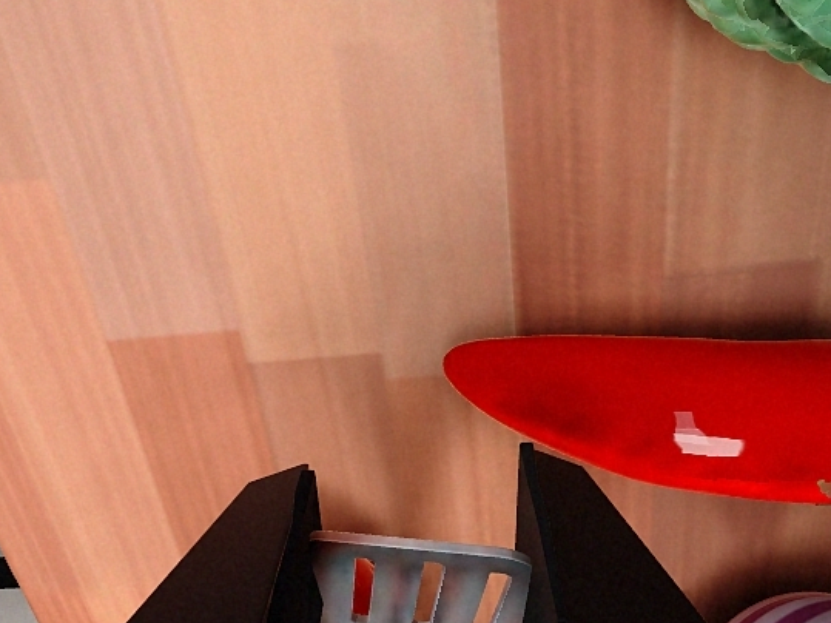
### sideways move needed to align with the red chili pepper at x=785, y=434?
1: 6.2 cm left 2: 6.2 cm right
2

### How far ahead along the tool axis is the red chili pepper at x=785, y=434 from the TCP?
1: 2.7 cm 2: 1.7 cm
2

